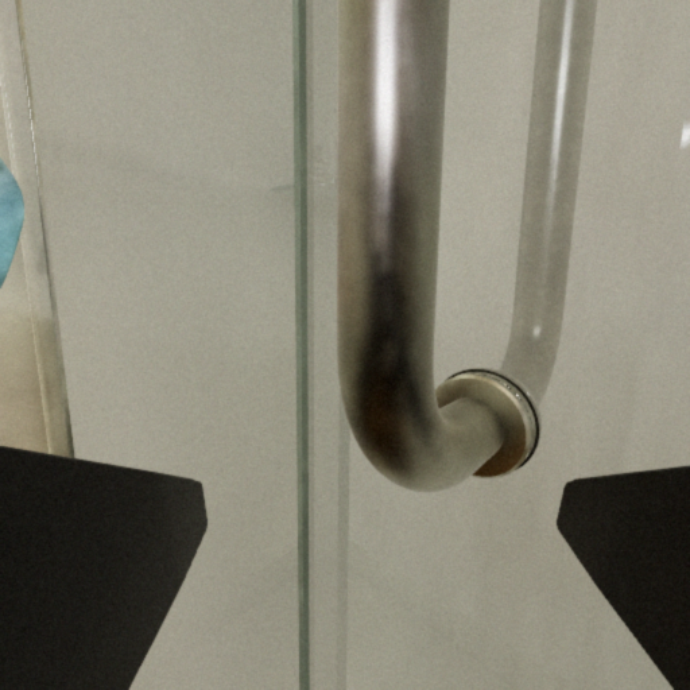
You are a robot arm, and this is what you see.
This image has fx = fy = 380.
Q: Along the gripper's pointing direction, how far is the fingertip plane from the spot at column 475, row 402 in centimetres? Number only.
A: 3.3
Q: Identify whether the spot at column 299, row 100 is left or right of the gripper in the image.
A: left
Q: Fingertips to the spot at column 440, row 100: how far in centimetres? Number only.
A: 7.4
Q: Which vertical adjustment, up or down in the camera picture, aims the jaws straight at the spot at column 299, row 100?
A: up
Q: How much more forward travel do the fingers need to be level with the spot at column 299, row 100 in centimetres? Number only.
A: 10.5
Q: Need to know: does aligning with the spot at column 475, row 402 require a leftward move of the jaws? (Y/N)
A: N
